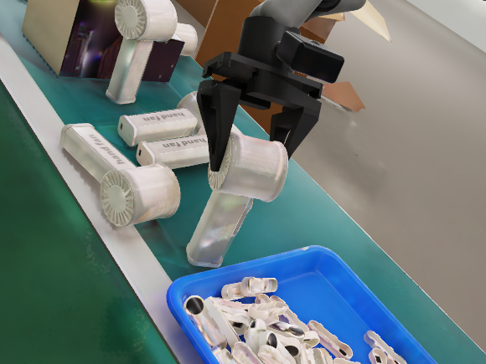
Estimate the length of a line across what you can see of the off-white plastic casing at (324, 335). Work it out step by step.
Real span ≈ 5.5 cm
Endpoints: (309, 322), (350, 358)
Span in pixels = √((350 - 309)² + (358 - 322)²) = 55 px
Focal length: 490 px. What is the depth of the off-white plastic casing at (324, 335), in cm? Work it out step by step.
Depth = focal length × real span / span in pixels = 490 × 5.5 / 55 = 49.0 cm
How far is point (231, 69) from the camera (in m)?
0.45
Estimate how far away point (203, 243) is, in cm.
49.6
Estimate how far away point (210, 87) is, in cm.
43.5
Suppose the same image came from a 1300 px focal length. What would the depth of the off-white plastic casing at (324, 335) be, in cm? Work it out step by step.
Depth = focal length × real span / span in pixels = 1300 × 5.5 / 55 = 130.0 cm
